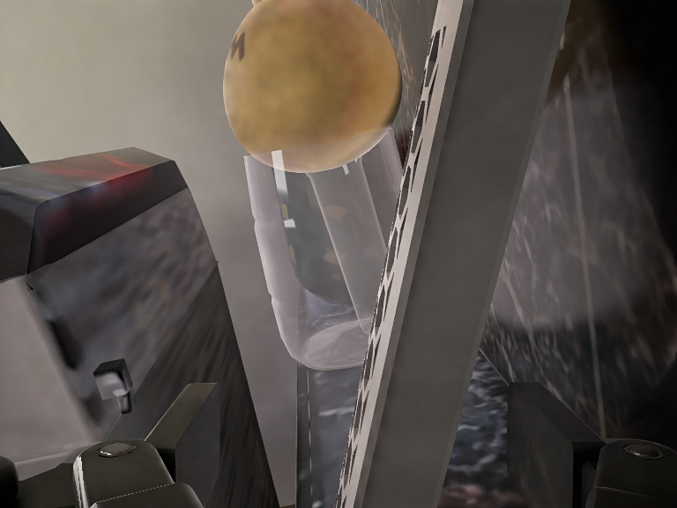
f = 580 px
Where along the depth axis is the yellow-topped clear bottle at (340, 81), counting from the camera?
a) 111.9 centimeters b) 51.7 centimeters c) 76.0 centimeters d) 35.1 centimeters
d
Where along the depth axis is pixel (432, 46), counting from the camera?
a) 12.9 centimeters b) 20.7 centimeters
a
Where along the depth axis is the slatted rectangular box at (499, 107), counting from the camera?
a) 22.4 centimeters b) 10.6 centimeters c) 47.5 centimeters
b
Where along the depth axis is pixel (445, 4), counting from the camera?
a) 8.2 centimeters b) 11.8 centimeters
b
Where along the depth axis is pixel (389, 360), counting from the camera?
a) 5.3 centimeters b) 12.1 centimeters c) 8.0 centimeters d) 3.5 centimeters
b
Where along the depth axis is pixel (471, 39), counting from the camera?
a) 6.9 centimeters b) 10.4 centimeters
b
